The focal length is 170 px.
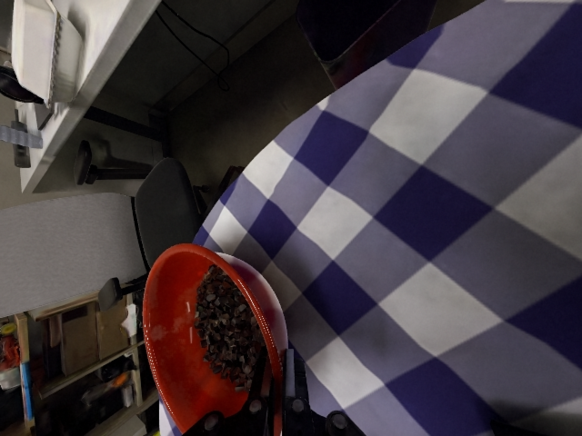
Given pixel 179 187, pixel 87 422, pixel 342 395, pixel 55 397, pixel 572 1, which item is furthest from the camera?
pixel 55 397

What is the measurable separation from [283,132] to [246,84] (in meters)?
1.275

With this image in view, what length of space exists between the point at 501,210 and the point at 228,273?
159mm

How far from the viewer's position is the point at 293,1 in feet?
2.904

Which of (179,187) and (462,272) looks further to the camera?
(179,187)

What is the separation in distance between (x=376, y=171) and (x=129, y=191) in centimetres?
182.9

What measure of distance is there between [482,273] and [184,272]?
23.5 centimetres

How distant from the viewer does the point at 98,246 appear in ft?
2.622

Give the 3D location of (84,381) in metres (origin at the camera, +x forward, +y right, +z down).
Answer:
(1.040, -1.261, 0.995)

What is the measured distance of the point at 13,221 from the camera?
0.714 meters

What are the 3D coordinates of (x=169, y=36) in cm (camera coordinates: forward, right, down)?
(99.1, -70.5, -105.4)

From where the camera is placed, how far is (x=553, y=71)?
3.20 inches

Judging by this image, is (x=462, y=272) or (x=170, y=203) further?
(x=170, y=203)

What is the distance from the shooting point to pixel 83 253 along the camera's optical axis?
77.0cm

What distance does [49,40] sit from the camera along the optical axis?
0.353m

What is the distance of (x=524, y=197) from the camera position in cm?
8.7

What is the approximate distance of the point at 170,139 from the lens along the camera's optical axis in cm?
155.7
